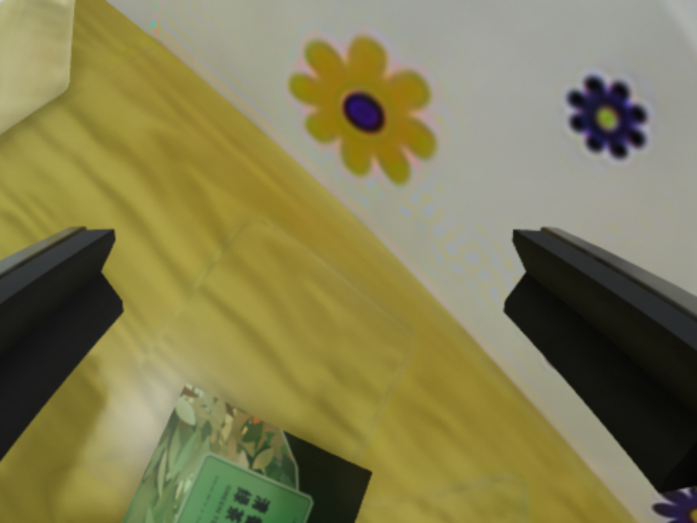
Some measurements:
How far off is the green tea bag at (233, 500) from whoever took this picture (millimeters)? Tell me briefly. Answer: 177 mm from the camera.
camera to the surface at (644, 309) longer than camera to the surface at (586, 329)? Answer: No
Camera-to-surface at (669, 331) range (millimeters)? Tell me briefly. Answer: The depth is 58 mm.
how far between the green tea bag at (233, 500) and the surface at (669, 331)
I need it in millimeters. Tell me briefly. Answer: That's roughly 168 mm.
Out of the surface at (195, 473) and the surface at (44, 280), which is closer in? Tell me briefly. Answer: The surface at (44, 280) is in front.
Report the depth value at the surface at (654, 285). I need it in millimeters. Tell me briefly. Answer: Looks like 74 mm.
Distance of the surface at (589, 284) from the lens (millimeters)? Tell me briefly. Answer: Maybe 80 mm.
